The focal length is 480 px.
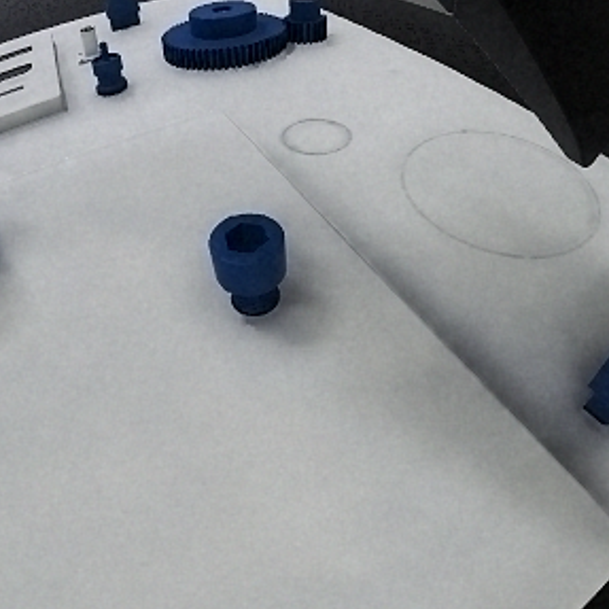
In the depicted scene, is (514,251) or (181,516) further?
(514,251)

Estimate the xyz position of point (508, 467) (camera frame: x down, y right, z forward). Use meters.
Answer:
(0.026, 0.030, 0.065)

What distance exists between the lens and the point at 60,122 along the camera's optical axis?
0.16m

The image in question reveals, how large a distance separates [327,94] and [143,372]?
134 mm

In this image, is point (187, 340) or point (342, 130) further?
point (342, 130)

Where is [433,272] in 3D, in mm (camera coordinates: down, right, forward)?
(-7, 30, 108)

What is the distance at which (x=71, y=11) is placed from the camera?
31.4cm

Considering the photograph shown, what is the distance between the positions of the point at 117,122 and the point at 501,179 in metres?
0.14

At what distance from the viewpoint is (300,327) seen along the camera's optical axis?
8.4cm

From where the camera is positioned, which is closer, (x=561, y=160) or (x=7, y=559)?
(x=7, y=559)

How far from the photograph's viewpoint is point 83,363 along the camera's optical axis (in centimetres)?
7.9

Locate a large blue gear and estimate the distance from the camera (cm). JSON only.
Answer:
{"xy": [242, 22], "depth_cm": 18.7}

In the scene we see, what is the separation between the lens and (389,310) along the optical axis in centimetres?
8.5

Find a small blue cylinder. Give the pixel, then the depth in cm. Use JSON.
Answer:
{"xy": [253, 266], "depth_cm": 7.4}

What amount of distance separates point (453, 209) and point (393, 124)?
4.8 centimetres

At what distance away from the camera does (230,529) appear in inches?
2.42

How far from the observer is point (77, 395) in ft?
0.24

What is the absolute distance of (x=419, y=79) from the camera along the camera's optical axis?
177 mm

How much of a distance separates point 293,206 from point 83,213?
5.1 cm
